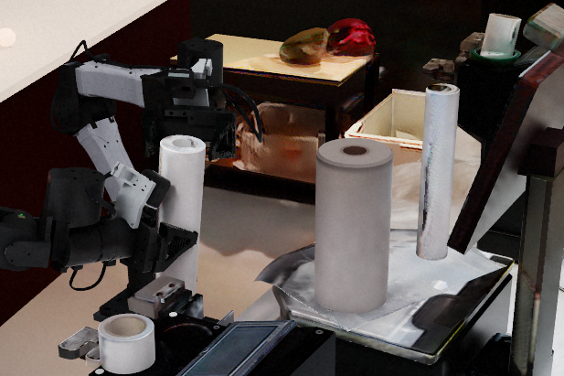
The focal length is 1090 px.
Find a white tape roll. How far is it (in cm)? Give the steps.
Position in the image: (136, 353)
Endpoints: (98, 345), (154, 342)
Size in pixels = sqrt((154 - 98)^2 + (345 - 342)^2) = 56 px
True size ≈ 5.9 cm
Distance from the camera = focal length * true size / size in pixels = 1090 * 5.9 / 56 = 114.8 cm
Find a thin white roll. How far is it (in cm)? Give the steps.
Position in the image: (442, 159)
Endpoints: (430, 260), (443, 84)
Size in pixels = sqrt((443 - 430)^2 + (260 - 84)^2) = 176 px
True size ≈ 29.9 cm
Distance from the camera = focal length * true size / size in pixels = 1090 * 29.9 / 176 = 185.2 cm
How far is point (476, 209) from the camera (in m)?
1.473
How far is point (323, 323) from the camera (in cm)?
168.8
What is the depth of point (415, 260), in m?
1.859
